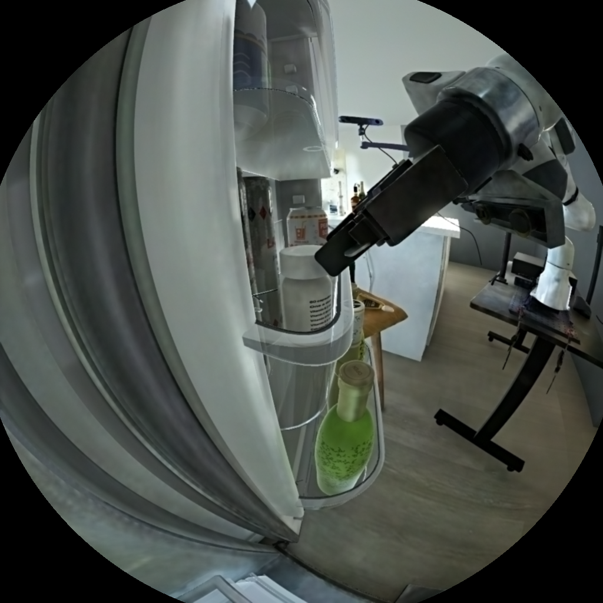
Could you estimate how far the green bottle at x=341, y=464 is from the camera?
18.3 cm
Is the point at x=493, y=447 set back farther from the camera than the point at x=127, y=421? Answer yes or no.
Yes
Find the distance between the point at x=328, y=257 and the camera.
14.7 cm
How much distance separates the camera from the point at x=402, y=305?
134.0 cm
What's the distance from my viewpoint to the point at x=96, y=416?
9.2 cm
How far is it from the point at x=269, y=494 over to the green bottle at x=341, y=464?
9.1 cm
